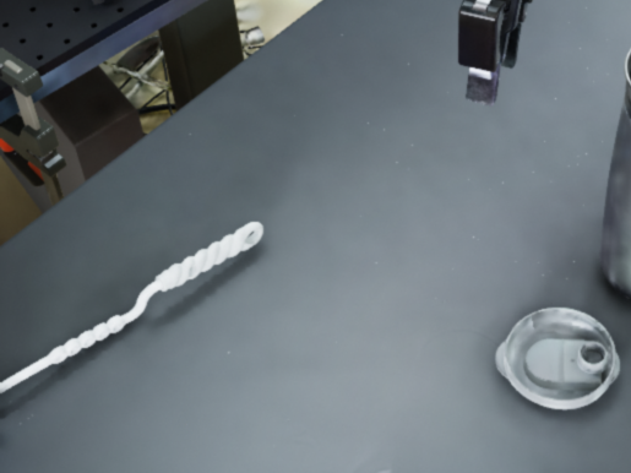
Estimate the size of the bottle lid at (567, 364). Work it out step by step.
Real size ≈ 8.8 cm
Endpoints: (521, 319), (599, 396)
Size in pixels = sqrt((599 - 521)^2 + (396 - 319)^2) = 110 px
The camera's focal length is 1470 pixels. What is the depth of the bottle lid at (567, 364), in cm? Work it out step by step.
Depth = focal length * real size / size in pixels = 1470 * 8.8 / 110 = 117.6 cm
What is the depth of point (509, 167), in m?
1.304
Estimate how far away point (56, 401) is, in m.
1.161
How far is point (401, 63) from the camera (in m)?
1.399
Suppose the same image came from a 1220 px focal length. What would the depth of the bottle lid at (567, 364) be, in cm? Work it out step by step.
Depth = focal length * real size / size in pixels = 1220 * 8.8 / 110 = 97.6 cm
